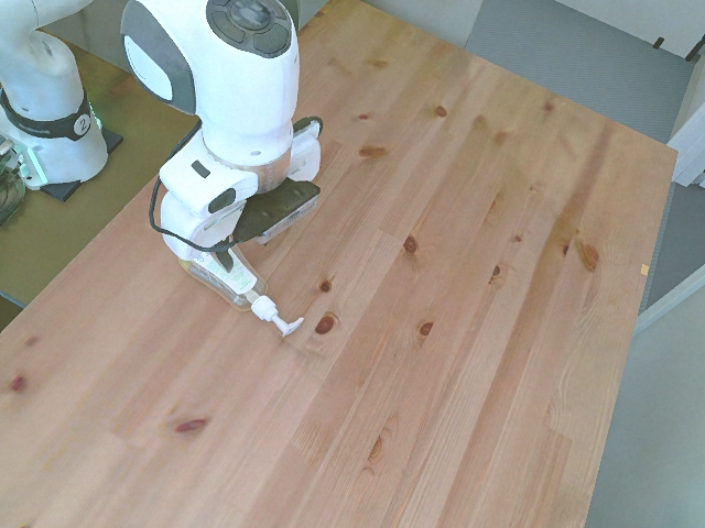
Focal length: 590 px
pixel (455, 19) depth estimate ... 117.5 centimeters
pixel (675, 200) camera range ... 212.7 centimeters
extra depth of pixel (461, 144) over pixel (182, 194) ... 48.0 centimeters
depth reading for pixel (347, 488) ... 70.1 centimeters
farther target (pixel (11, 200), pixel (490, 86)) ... Pixel (490, 86)
